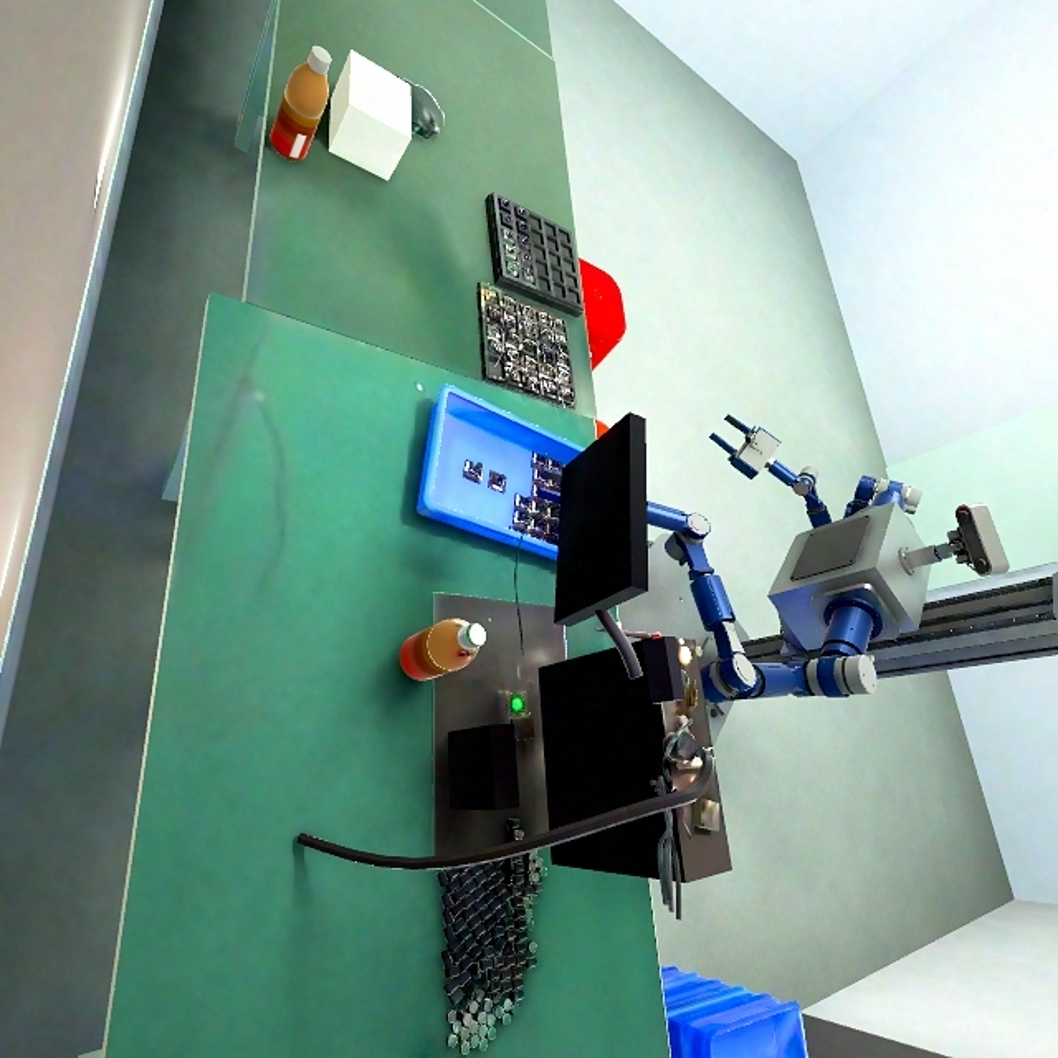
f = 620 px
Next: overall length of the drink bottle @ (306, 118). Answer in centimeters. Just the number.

19.4

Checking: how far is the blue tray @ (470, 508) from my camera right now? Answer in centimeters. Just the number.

112.1

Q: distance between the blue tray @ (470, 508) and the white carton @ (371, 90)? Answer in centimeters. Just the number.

81.6

